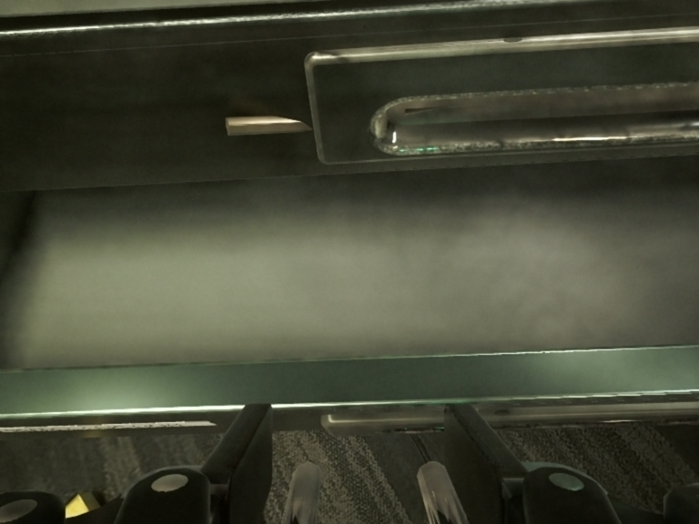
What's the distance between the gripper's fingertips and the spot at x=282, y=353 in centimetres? 11.9 cm.
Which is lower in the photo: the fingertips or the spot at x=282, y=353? The fingertips.
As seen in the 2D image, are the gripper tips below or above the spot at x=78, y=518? Above.
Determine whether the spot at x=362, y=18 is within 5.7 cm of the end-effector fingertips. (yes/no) No.
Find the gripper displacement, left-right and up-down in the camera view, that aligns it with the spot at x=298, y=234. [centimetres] Left: 3.4 cm; up: 6.0 cm.
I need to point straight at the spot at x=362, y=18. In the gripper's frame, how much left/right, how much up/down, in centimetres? Right: 0.1 cm; up: 11.6 cm.
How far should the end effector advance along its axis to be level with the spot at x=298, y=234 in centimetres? 14.8 cm.
